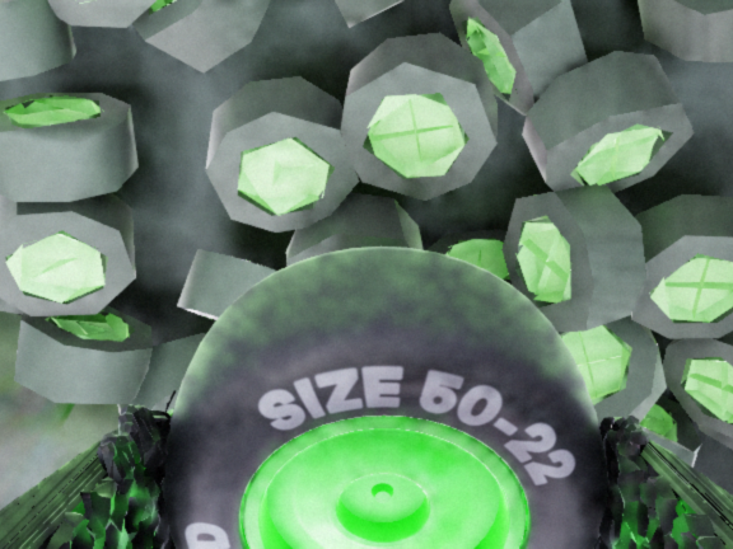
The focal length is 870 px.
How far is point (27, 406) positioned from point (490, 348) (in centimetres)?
28.4

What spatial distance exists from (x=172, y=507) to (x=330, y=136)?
7.17 inches

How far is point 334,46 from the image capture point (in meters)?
0.305

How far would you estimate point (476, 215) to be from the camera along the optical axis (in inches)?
13.31

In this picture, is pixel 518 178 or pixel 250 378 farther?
pixel 518 178

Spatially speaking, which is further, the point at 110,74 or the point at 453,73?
the point at 110,74

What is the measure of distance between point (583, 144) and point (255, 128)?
0.097 metres

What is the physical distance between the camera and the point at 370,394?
0.280ft

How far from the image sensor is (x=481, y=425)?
3.45 inches

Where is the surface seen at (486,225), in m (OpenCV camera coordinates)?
(0.047, -0.019, 0.340)

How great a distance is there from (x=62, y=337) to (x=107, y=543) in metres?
0.224

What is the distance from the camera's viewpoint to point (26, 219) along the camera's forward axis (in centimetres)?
25.7

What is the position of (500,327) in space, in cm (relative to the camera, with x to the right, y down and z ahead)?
(1.4, 0.5, 9.0)

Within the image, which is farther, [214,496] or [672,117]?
[672,117]

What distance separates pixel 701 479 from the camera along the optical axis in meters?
0.082

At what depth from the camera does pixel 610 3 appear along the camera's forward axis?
0.297 m

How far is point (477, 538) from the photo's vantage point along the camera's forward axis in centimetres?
10.2

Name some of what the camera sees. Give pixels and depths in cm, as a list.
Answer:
- black tire (369,352): 8.4 cm
